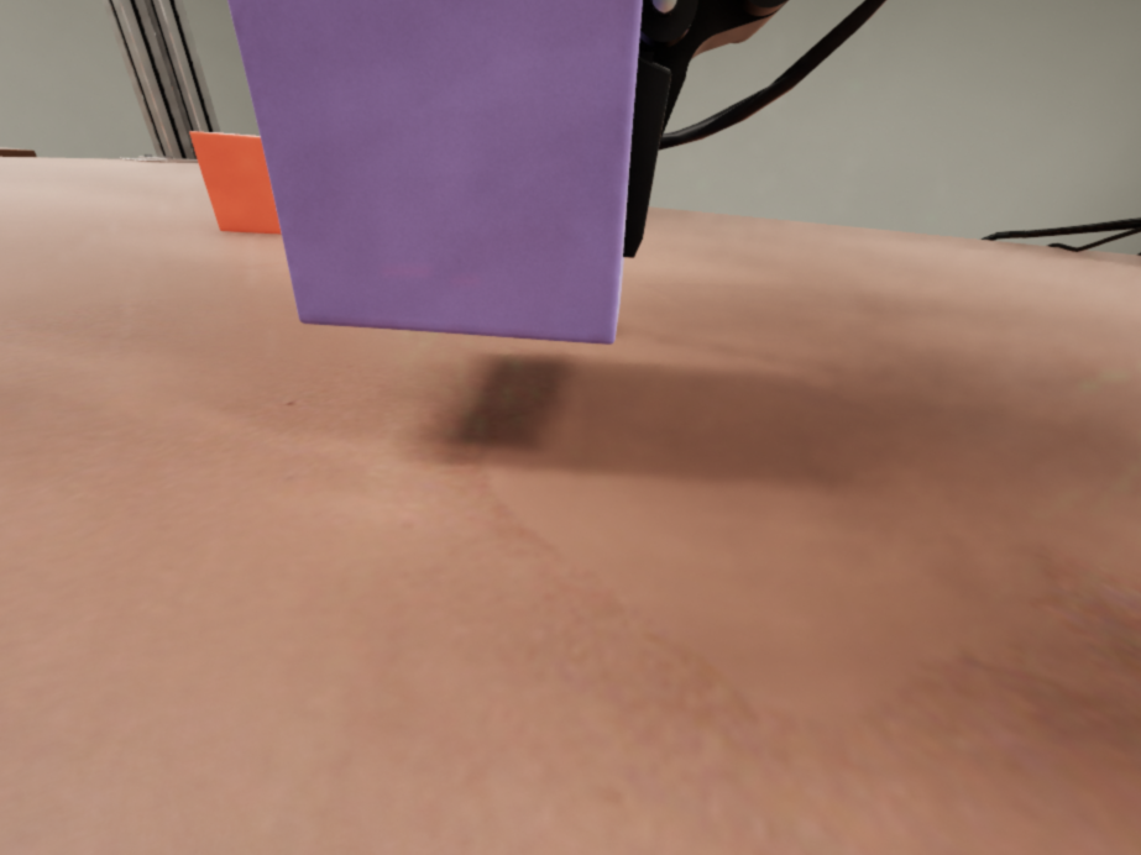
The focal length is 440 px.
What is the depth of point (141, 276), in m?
0.20
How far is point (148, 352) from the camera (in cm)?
13.6
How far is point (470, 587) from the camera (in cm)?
7.1
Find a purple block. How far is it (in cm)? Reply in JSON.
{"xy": [377, 116], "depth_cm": 6.9}
